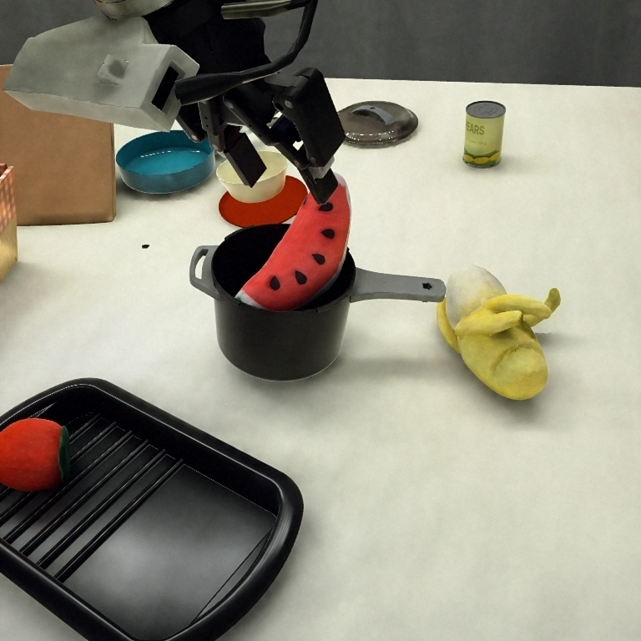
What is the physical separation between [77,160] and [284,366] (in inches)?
15.59

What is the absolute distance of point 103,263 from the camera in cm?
76.7

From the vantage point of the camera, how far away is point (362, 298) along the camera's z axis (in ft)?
1.935

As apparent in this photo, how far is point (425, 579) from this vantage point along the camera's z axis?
47.4 centimetres

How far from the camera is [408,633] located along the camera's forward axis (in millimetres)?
449

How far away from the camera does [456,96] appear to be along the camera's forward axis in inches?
39.78

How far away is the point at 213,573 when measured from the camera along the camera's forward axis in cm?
48.4

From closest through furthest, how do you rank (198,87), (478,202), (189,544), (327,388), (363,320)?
(198,87) < (189,544) < (327,388) < (363,320) < (478,202)

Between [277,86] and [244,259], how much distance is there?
8.34 inches

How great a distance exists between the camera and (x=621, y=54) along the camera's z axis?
150.1cm

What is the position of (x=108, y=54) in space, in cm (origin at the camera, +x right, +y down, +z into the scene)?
(-10.3, -12.9, 36.9)

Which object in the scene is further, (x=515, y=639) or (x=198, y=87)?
(x=515, y=639)

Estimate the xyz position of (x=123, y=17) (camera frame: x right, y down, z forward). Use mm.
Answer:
(-107, -164, 410)

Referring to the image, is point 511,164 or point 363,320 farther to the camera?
point 511,164

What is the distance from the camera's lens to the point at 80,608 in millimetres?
439

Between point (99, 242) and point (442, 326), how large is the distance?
1.254ft

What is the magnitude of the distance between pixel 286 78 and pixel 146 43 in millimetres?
100
